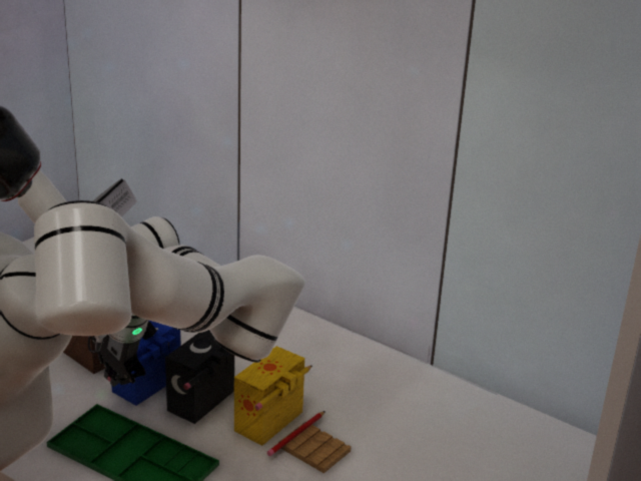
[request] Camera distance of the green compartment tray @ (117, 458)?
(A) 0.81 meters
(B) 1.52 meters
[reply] (B)
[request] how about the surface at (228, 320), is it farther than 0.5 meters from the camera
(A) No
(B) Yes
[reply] (B)
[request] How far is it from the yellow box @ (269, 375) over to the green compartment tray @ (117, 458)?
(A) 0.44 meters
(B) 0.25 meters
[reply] (B)
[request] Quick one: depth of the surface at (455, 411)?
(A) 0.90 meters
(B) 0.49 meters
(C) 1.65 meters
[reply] (C)
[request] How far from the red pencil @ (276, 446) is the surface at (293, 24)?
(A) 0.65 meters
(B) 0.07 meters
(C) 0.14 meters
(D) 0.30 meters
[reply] (A)
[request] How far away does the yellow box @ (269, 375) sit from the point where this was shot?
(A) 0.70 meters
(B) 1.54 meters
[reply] (B)
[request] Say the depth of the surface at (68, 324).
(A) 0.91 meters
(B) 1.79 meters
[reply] (A)
